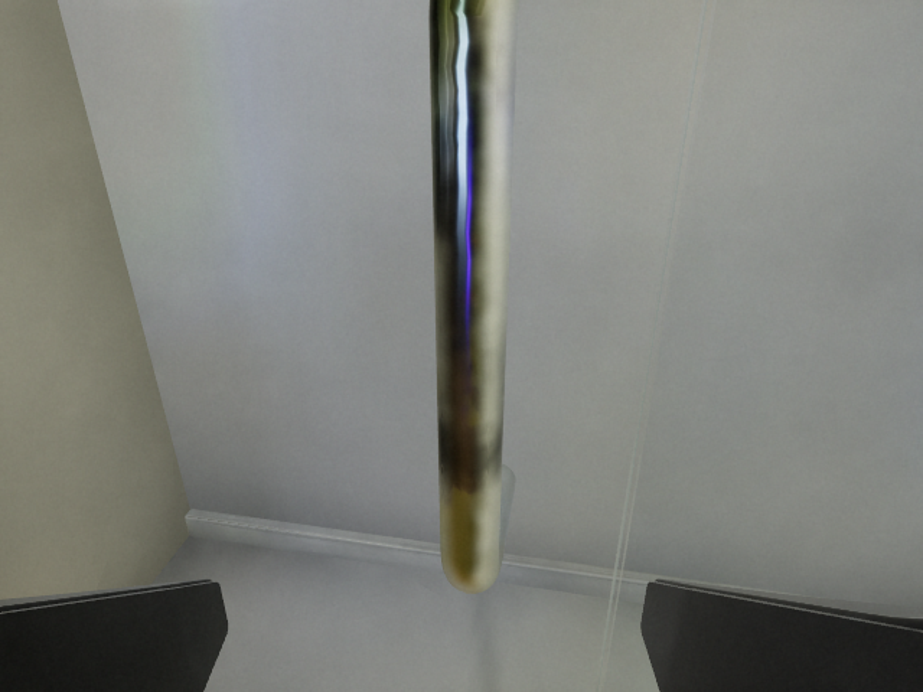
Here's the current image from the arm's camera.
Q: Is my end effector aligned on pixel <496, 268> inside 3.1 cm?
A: no
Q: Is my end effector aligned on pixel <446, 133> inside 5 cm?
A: no
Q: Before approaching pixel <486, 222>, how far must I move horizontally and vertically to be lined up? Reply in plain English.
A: Needs 1.1 cm to the right and 5.3 cm up to point at pixel <486, 222>.
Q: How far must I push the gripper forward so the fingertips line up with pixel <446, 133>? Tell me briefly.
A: About 6.2 cm along the axis.
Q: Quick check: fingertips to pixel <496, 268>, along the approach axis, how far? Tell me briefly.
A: Around 6.4 cm forward.
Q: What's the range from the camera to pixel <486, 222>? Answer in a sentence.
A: The camera is 14.4 cm from pixel <486, 222>.
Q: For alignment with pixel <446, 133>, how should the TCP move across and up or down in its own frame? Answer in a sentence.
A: The sideways and vertical offset from the gripper's axis to pixel <446, 133> is 0.2 cm to the right and 7.2 cm up.
